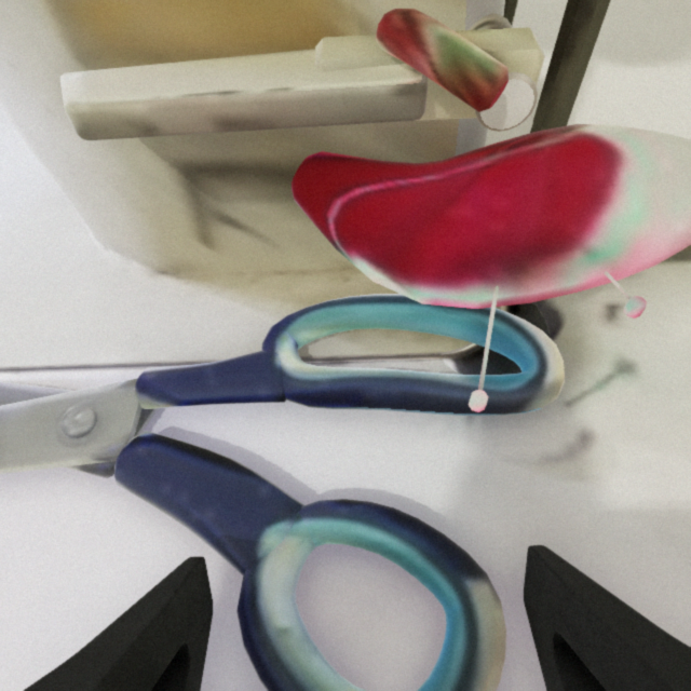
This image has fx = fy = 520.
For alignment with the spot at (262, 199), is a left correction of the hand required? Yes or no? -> Yes
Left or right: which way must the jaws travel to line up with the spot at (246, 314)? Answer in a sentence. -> The spot at (246, 314) lies to the gripper's left.
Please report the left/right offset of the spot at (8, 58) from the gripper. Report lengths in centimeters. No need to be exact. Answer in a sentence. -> The lateral shift required before the jaws line up with the spot at (8, 58) is 8cm to the left.
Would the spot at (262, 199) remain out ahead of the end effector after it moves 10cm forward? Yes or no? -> No
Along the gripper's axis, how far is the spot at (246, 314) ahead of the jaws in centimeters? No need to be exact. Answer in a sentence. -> The approach-axis offset between the TCP and the spot at (246, 314) is 7cm.
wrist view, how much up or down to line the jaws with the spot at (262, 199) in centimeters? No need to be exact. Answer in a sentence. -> The vertical component of the spot at (262, 199)'s offset from the gripper axis, in the wrist image, is 7cm up.
